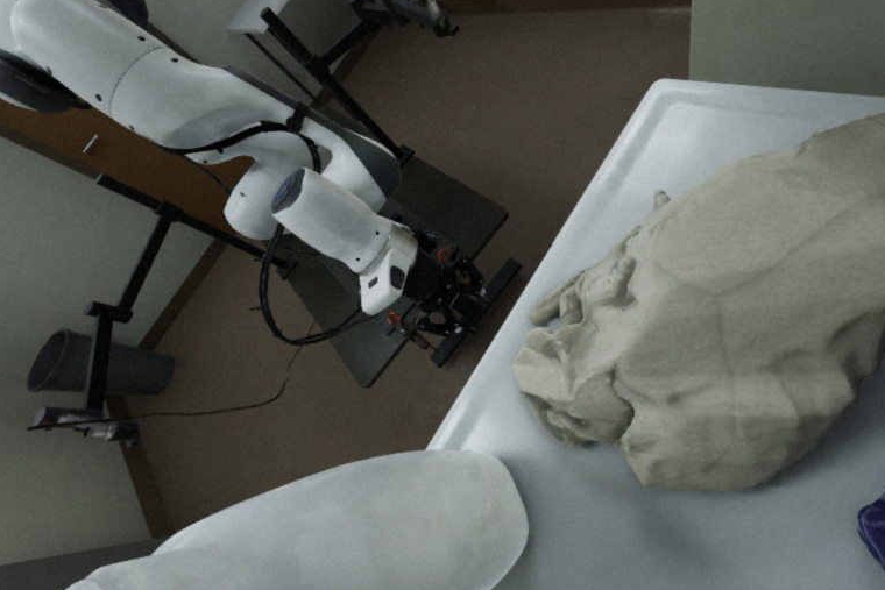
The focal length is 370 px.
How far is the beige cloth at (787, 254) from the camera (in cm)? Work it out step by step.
Actual size ≈ 15.1 cm
Endpoints: (718, 172), (880, 364)
Size in pixels = √((880 - 718)² + (364 - 172)²) = 251 px
Distance from the camera = focal length × actual size / size in pixels = 370 × 15.1 / 251 = 22.3 cm
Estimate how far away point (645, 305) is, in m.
0.248
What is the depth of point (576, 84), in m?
2.037
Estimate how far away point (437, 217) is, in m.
1.057
